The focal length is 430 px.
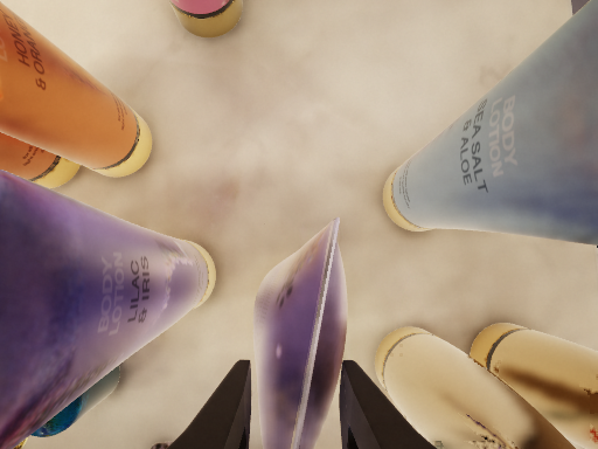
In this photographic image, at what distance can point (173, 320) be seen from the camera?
0.208m

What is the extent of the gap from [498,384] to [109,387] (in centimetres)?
21.9

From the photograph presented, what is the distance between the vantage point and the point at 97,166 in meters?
0.259

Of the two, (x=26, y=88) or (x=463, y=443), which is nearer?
(x=463, y=443)

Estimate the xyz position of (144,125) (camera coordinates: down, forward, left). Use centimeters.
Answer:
(-6.4, 28.3, 10.1)

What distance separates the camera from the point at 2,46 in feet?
0.512

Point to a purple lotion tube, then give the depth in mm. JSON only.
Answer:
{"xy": [310, 299], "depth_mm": 104}

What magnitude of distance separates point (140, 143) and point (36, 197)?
0.169 metres

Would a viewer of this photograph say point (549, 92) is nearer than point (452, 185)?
Yes

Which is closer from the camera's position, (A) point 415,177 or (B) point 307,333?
(B) point 307,333

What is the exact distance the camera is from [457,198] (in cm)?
18.6

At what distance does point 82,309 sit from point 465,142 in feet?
0.494

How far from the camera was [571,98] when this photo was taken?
123 mm

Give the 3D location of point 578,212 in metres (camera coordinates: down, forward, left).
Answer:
(-0.004, 0.125, -0.081)

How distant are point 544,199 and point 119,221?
14.7 cm

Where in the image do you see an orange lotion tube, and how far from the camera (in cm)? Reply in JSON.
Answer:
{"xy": [49, 96], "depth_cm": 17.9}

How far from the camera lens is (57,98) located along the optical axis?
185 mm

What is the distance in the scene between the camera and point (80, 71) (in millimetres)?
210

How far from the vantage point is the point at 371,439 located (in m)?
0.072
